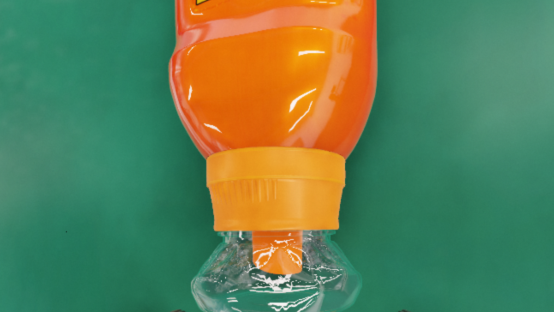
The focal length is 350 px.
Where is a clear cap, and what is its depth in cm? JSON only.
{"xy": [224, 284], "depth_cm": 11.3}
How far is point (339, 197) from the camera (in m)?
0.135
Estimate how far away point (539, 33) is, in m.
0.152
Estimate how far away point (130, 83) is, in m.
0.216
